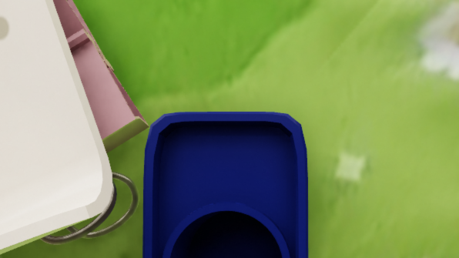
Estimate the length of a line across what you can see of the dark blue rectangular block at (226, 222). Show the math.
Physical size ~ 2.5 cm
Edge pixels: (143, 222), (308, 222)
Size in pixels = 308 - 143 = 165 px
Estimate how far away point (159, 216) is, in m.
0.104
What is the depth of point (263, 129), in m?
0.105
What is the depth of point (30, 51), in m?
0.099
